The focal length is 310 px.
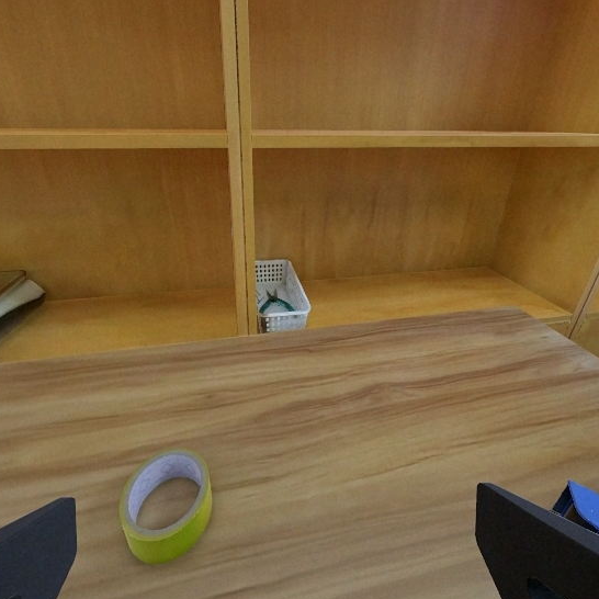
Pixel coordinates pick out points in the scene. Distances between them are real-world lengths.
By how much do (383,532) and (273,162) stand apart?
744mm

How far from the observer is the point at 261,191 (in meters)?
0.81

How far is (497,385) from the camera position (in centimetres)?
59.6

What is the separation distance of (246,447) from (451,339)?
472mm

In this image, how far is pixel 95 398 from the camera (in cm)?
52.3

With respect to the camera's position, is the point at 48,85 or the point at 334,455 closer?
the point at 334,455

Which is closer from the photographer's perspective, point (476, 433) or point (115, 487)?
point (115, 487)

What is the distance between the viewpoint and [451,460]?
1.563ft

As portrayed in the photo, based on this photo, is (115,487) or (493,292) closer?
(115,487)

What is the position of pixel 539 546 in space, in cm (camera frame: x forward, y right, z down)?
(6.2, 4.0, 4.0)

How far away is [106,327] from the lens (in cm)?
74.8

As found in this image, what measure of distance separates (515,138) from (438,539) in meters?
0.65

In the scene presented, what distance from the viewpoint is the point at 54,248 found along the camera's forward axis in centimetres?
76.2

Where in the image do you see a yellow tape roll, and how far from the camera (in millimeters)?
[190,523], 356 millimeters

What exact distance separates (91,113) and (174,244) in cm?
35.7

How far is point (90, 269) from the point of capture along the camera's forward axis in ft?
2.67

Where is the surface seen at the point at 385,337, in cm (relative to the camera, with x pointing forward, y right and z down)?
(69.4, 17.9, 6.9)

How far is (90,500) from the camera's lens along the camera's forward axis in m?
0.40
